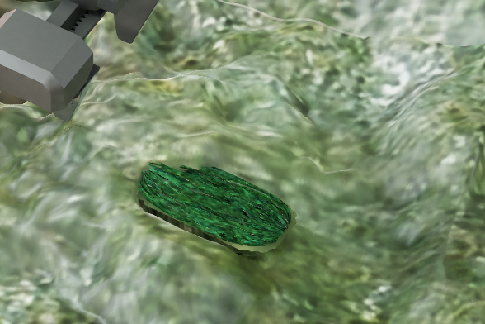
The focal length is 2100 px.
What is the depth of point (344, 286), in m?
1.422
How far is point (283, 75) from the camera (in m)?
1.564
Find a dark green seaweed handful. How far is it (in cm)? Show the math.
Location: (234, 216)
Endpoints: (141, 173), (286, 236)
Size in the image = sqrt((286 - 141)^2 + (236 - 173)^2) = 158 px
Real size: about 11.1 cm
Depth = focal length * real size / size in the image = 2100 * 11.1 / 158 = 147.5 cm
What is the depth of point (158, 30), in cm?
160.9
